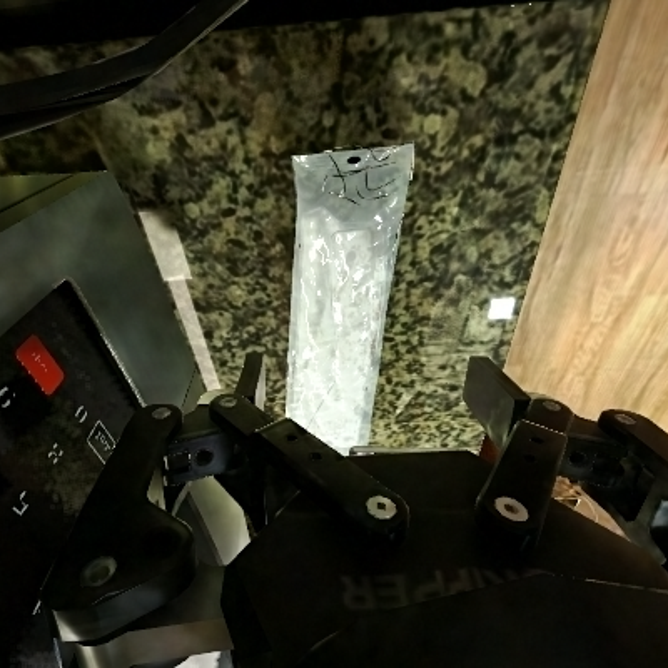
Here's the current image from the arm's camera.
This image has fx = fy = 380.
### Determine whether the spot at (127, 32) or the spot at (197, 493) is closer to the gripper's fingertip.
The spot at (197, 493)

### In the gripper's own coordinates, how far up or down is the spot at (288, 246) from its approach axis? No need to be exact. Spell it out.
Five centimetres up

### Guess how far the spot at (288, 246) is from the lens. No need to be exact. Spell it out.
Nineteen centimetres

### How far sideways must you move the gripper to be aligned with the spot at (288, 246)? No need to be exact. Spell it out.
Three centimetres left

